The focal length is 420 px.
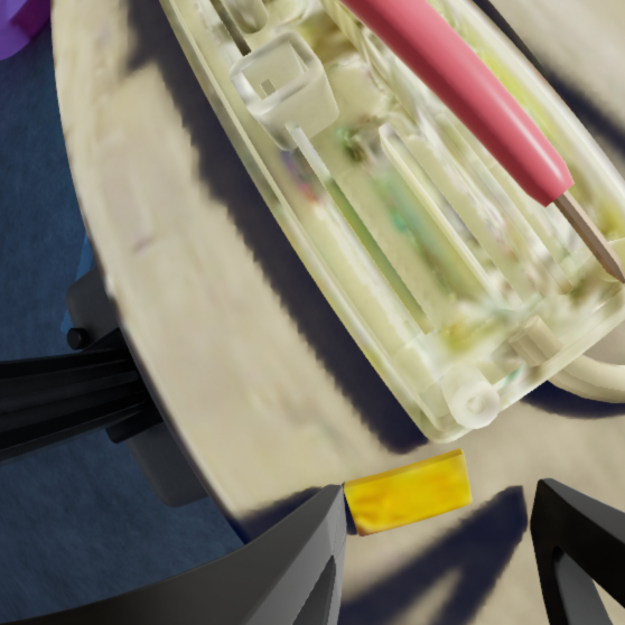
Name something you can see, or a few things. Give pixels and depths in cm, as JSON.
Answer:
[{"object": "small yellow-orange block", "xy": [375, 503], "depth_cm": 8.1}]

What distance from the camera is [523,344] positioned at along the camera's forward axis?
68mm

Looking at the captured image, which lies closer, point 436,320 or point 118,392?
point 436,320

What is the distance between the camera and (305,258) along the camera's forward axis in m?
0.07

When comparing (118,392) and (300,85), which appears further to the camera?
(118,392)

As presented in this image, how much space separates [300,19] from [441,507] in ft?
0.37

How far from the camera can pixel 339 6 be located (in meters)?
0.07

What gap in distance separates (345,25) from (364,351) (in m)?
0.07

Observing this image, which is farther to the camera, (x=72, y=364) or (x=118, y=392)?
(x=118, y=392)

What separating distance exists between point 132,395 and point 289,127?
23.22 inches

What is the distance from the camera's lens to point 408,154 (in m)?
0.07

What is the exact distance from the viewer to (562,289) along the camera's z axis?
0.06 m

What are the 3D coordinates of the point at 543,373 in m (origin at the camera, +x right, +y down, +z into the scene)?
(0.039, 0.012, 0.066)

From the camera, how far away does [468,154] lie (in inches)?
2.51

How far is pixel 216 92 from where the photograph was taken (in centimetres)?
7.7

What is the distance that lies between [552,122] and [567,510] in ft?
0.24

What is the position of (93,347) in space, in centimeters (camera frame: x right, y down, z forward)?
(-35.9, 7.4, 63.4)

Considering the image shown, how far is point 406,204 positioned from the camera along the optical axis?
0.08 meters
